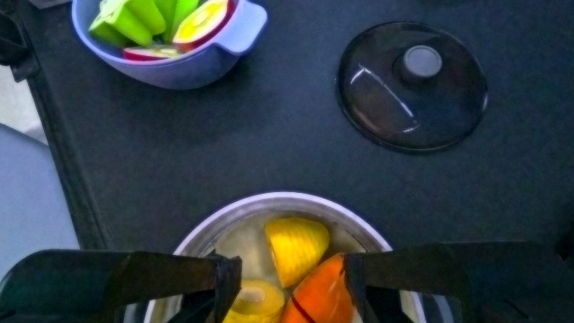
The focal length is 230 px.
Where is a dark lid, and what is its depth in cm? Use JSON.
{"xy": [397, 77], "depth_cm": 17.7}
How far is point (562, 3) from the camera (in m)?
0.207
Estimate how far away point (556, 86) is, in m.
0.185
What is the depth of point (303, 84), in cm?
19.4
